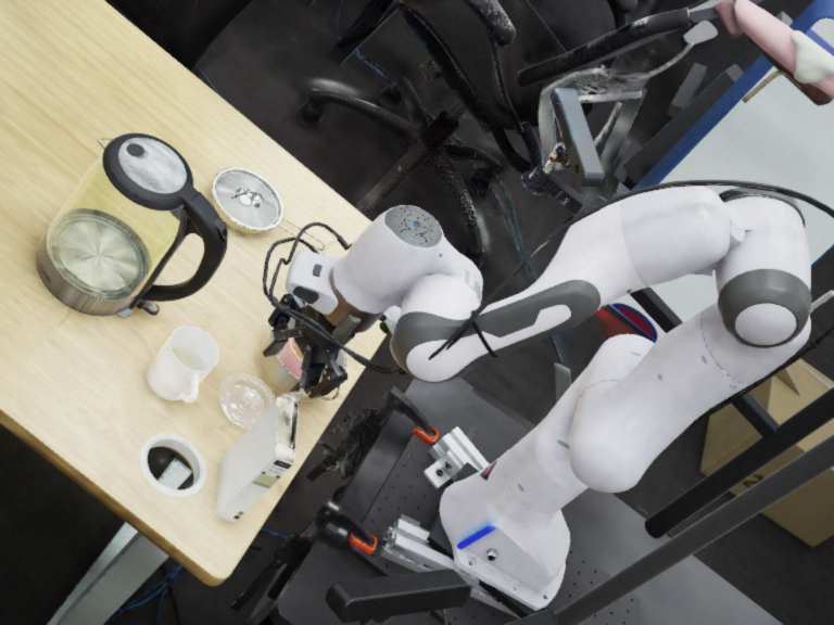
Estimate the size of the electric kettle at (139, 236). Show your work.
Physical size ≈ 21.0 cm
Endpoints: (69, 197), (211, 277)
Size in the image = √((211 - 69)² + (277 - 197)²) = 163 px
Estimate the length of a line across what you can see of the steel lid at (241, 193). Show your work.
Physical size ≈ 12.1 cm
Endpoints: (219, 171), (275, 227)
Size in the image = √((275 - 219)² + (227 - 171)²) = 79 px
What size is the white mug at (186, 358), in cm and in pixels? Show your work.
Physical size ≈ 10.5 cm
Endpoints: (163, 398), (203, 330)
Size in the image = √((203 - 163)² + (398 - 330)²) = 79 px
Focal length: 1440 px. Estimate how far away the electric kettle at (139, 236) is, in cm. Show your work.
Distance from the camera = focal length × physical size / size in the image = 1440 × 21.0 / 163 = 185.5 cm
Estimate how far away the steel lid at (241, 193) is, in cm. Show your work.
Distance from the camera = focal length × physical size / size in the image = 1440 × 12.1 / 79 = 220.6 cm
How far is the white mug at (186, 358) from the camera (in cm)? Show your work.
Distance from the camera = focal length × physical size / size in the image = 1440 × 10.5 / 79 = 191.4 cm
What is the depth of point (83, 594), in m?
2.38
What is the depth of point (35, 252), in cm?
196.2
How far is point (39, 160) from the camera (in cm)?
206.1
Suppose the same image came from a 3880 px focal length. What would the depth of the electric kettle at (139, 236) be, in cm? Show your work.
Distance from the camera = focal length × physical size / size in the image = 3880 × 21.0 / 163 = 499.9 cm
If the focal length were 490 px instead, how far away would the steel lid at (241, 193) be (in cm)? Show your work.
Distance from the camera = focal length × physical size / size in the image = 490 × 12.1 / 79 = 75.1 cm
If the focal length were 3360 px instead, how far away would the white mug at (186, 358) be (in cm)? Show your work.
Distance from the camera = focal length × physical size / size in the image = 3360 × 10.5 / 79 = 446.6 cm
